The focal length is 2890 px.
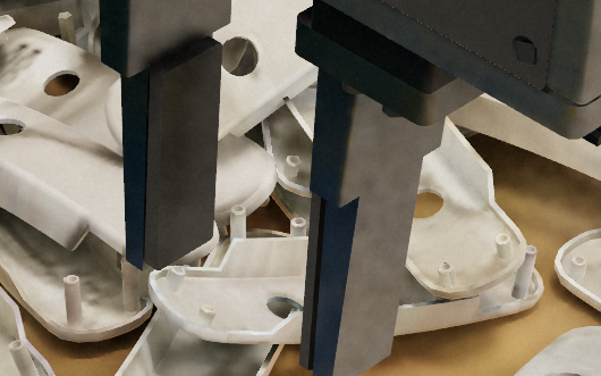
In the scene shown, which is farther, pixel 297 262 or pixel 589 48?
pixel 297 262

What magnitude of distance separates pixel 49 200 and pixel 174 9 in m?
0.151

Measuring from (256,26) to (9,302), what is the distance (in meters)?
0.084

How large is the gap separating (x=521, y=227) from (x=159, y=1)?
7.70 inches

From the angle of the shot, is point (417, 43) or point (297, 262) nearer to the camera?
point (417, 43)

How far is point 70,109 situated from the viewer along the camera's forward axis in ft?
2.152

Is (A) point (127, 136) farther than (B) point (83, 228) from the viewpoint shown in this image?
No

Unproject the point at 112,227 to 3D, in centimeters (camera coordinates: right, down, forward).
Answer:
(-4.0, 0.8, 61.0)

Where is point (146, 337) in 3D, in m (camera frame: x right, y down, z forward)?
(-0.032, 0.031, 0.598)

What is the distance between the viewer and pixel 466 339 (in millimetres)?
616

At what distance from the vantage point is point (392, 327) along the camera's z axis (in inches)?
19.09

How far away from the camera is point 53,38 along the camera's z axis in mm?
678

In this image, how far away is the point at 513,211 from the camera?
65.4 cm

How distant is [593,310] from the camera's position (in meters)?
0.625

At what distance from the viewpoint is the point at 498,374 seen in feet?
1.989

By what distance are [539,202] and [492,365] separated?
6.0 centimetres

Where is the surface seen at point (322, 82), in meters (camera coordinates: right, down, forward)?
(0.003, -0.016, 0.440)

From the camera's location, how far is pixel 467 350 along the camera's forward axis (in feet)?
2.010

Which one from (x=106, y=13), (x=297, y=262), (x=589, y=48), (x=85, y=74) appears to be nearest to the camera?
(x=589, y=48)

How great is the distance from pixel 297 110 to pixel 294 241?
0.045 meters

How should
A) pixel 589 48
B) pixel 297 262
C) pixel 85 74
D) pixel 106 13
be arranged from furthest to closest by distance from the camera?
pixel 85 74 > pixel 297 262 > pixel 106 13 > pixel 589 48

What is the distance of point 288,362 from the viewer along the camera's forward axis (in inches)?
23.94
